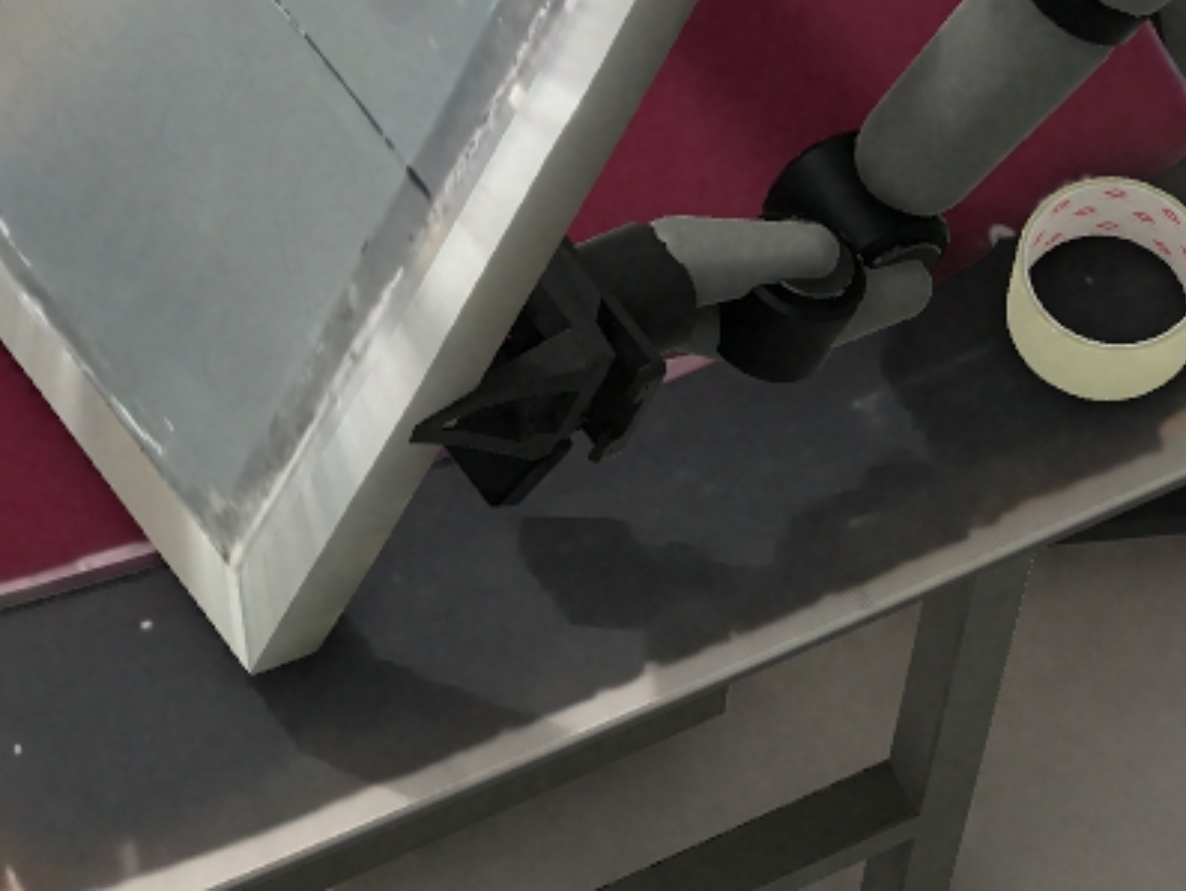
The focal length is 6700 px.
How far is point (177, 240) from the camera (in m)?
2.782
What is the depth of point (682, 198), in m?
2.959
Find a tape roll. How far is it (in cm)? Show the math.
Pixel: (1041, 339)
Endpoints: (1082, 397), (1136, 179)
Size in pixels = √((1136 − 1082)² + (397 − 179)²) = 225 px
True size ≈ 9.7 cm
Distance = focal length × true size / size in pixels = 6700 × 9.7 / 225 = 288.8 cm
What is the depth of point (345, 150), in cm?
268.4
